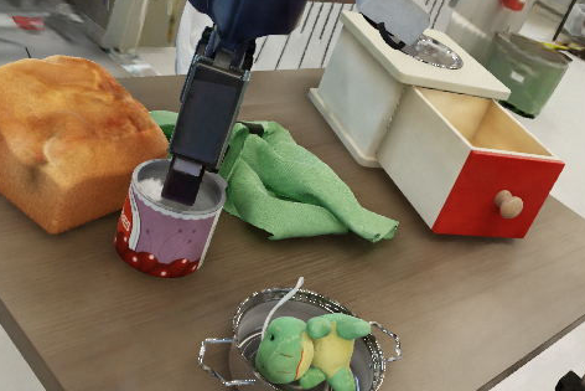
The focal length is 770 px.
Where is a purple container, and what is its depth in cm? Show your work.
Location: (158, 232)
Edge pixels: (118, 220), (208, 247)
Apparent span = sqrt((208 - 118)**2 + (247 - 220)**2) = 94 px
Physical span ~ 6.3 cm
Distance = focal length * physical span / apparent span = 770 * 6.3 / 94 = 51.6 cm
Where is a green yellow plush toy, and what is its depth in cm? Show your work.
Location: (274, 359)
Edge pixels: (264, 323), (353, 347)
Apparent span = sqrt((353 - 264)**2 + (347 - 323)**2) = 92 px
Physical span ~ 5.8 cm
Distance = focal length * physical span / apparent span = 770 * 5.8 / 92 = 48.5 cm
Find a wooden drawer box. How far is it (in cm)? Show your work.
Location: (366, 92)
Edge pixels: (338, 38), (534, 218)
Apparent span = sqrt((534 - 338)**2 + (218 - 38)**2) = 266 px
Physical span ~ 28.5 cm
Distance = focal length * physical span / apparent span = 770 * 28.5 / 266 = 82.5 cm
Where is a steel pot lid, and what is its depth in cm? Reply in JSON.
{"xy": [431, 46], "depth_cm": 83.7}
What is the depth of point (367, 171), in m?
0.78
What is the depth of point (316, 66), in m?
1.37
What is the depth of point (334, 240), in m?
0.64
